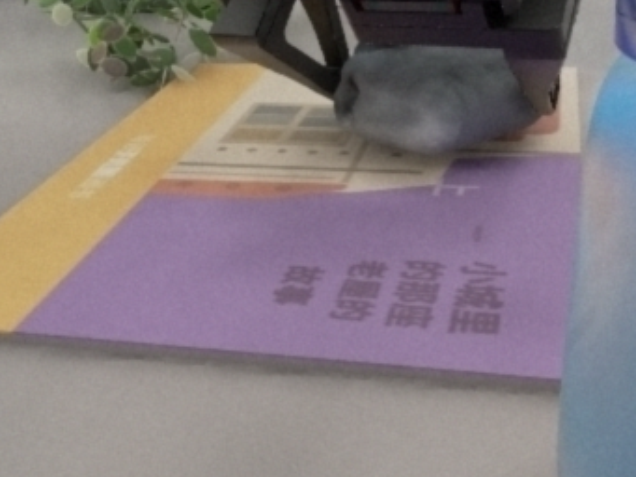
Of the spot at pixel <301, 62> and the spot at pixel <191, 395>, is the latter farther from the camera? No
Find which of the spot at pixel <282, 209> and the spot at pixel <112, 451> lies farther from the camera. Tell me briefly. The spot at pixel <282, 209>, I'd say.
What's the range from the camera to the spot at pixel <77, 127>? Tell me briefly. 44.2 cm or so.
